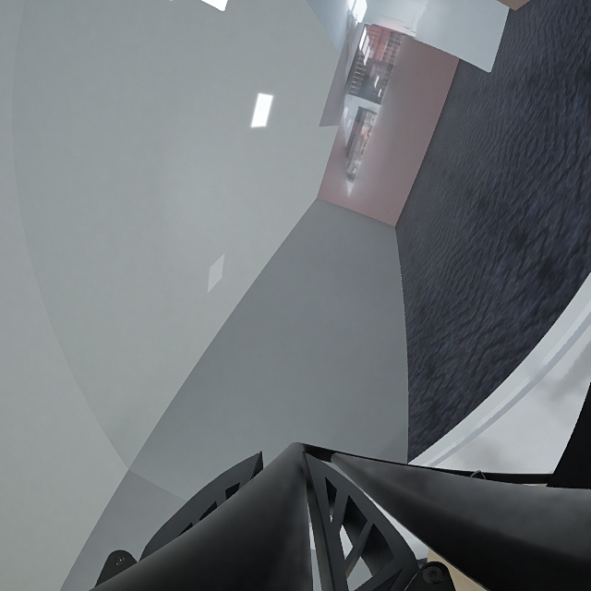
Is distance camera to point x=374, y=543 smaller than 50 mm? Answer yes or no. No
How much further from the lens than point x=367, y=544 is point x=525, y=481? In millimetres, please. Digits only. 210
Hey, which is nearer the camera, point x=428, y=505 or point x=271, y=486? point x=271, y=486
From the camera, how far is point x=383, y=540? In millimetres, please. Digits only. 59
